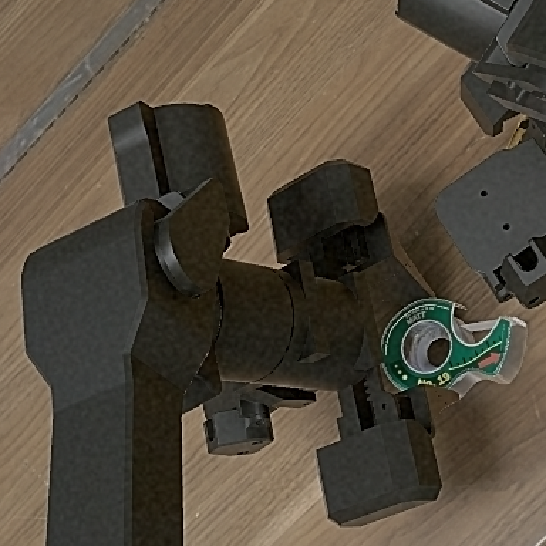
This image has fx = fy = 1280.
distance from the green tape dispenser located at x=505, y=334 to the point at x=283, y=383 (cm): 14.5
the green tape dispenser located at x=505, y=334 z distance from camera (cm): 70.2
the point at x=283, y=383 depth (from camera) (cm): 62.7
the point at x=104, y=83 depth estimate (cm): 92.0
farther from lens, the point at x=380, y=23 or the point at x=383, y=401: point at x=380, y=23
